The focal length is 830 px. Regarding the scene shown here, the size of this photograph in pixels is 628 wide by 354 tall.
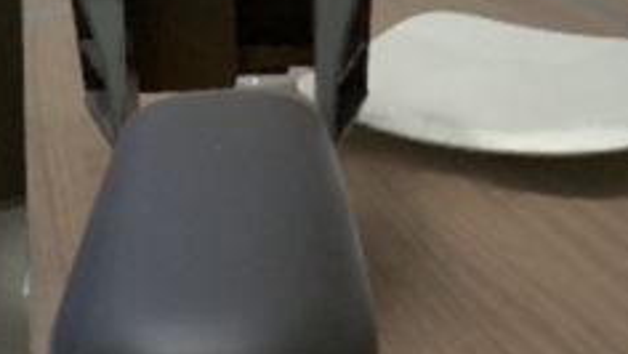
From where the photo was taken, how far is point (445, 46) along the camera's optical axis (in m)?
0.59

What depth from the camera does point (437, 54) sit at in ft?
1.90

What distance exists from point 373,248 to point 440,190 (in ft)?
0.22

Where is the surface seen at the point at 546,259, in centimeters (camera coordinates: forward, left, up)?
(35.8, -10.0, -3.6)

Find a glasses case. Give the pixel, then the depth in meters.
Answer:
[222,195], 0.196 meters

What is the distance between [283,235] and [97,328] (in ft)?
0.15

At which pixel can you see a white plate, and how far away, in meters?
(533, 86), 0.534 meters

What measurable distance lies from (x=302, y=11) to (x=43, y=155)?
0.650 feet

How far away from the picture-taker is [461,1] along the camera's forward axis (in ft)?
2.44

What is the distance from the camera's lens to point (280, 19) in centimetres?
35.1

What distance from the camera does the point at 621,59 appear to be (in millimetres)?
545

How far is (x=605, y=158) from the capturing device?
44.7cm

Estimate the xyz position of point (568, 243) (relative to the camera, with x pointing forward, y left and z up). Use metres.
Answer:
(0.370, -0.113, -0.030)

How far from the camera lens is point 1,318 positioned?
5.946ft

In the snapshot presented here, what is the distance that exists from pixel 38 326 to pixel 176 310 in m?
0.19

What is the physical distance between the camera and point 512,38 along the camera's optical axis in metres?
0.59
